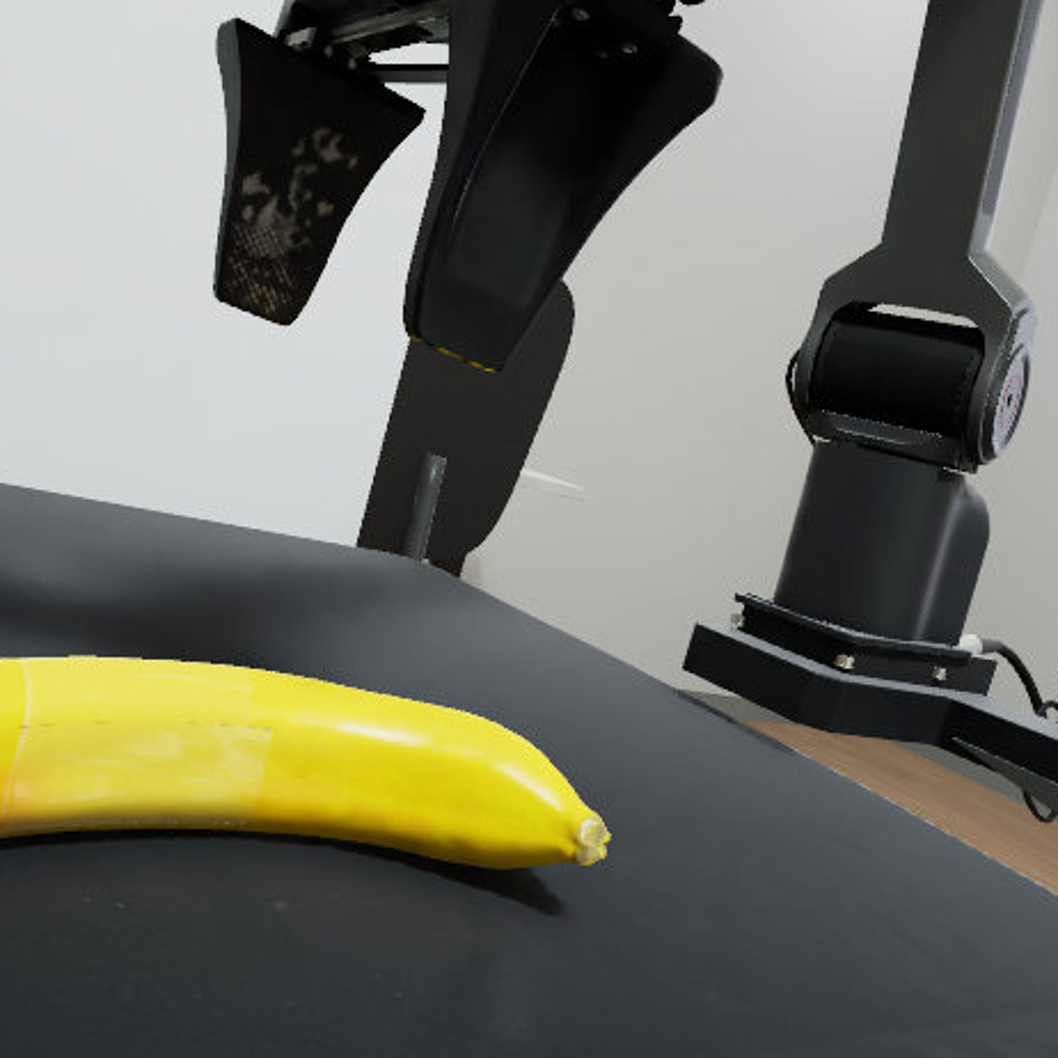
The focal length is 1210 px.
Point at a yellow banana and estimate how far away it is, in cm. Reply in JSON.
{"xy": [314, 770], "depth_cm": 27.8}
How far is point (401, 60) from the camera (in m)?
0.73
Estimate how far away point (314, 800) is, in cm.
27.9
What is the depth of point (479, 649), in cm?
57.2
